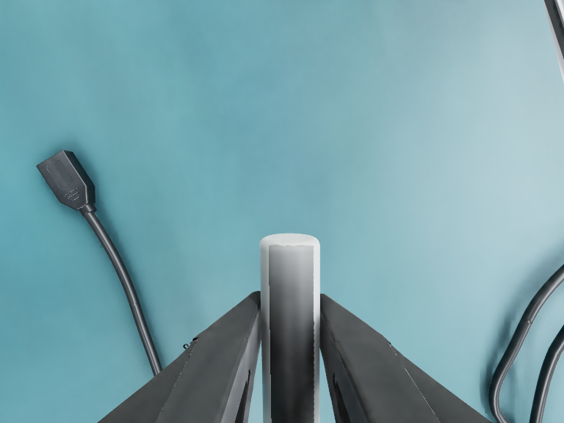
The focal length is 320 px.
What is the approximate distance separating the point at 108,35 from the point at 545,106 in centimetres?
24.2

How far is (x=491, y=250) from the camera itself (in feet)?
0.609

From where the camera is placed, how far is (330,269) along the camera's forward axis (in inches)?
7.31

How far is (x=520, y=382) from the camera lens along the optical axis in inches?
7.51

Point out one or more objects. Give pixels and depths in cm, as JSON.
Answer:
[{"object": "black cable", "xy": [515, 343], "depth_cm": 17.9}, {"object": "rounded bar", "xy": [282, 266], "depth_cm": 8.0}]

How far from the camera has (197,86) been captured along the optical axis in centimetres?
17.9

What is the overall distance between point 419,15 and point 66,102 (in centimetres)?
19.8

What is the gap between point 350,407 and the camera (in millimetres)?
61

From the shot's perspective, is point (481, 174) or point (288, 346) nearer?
point (288, 346)

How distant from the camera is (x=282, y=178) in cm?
18.2

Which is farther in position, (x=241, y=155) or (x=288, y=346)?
(x=241, y=155)

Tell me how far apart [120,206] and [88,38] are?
0.093m

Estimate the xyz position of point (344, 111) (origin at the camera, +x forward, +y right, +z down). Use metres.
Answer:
(0.180, 0.034, -0.055)

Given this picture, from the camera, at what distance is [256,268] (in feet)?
0.608

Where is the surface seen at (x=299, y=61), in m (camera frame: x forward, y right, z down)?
(0.178, 0.009, -0.082)

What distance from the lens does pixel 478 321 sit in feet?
0.618

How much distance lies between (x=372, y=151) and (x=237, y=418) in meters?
0.148
